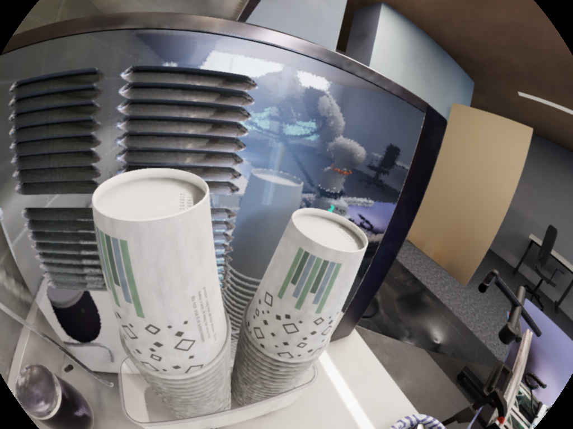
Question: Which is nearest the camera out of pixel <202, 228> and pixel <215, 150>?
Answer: pixel <202, 228>

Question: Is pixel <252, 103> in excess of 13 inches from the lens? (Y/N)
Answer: N

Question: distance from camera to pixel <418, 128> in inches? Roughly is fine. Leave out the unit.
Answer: 9

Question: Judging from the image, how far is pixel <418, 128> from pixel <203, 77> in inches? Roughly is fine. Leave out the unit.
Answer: 9

